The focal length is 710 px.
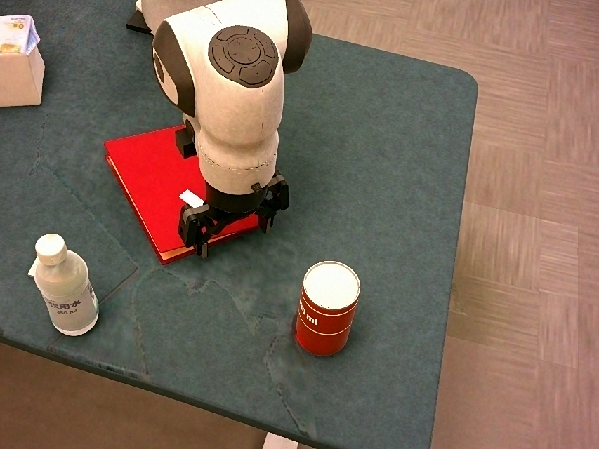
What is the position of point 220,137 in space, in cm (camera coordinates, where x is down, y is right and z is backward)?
(-9.0, -8.1, -72.3)

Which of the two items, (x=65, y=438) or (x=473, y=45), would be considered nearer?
(x=65, y=438)

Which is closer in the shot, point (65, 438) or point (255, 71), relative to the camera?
point (255, 71)

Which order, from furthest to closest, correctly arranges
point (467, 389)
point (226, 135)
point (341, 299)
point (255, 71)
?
point (467, 389), point (341, 299), point (226, 135), point (255, 71)

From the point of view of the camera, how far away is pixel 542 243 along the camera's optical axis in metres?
1.964

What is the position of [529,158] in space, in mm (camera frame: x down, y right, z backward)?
(-201, 695, -2161)

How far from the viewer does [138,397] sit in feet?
5.245

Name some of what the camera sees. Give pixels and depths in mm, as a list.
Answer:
- tissue pack [6, 47]: 1024 mm
- red can [319, 336]: 834 mm

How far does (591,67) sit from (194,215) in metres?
2.025

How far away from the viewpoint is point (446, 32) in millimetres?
2509

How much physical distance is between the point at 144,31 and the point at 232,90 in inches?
24.52

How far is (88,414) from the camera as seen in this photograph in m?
1.564

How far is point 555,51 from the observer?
248.9cm

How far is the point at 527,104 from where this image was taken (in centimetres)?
230.8

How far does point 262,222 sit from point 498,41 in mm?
1832

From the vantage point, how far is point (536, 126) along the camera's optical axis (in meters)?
2.249

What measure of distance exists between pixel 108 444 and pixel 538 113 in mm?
1633

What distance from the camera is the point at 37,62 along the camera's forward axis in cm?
110.4
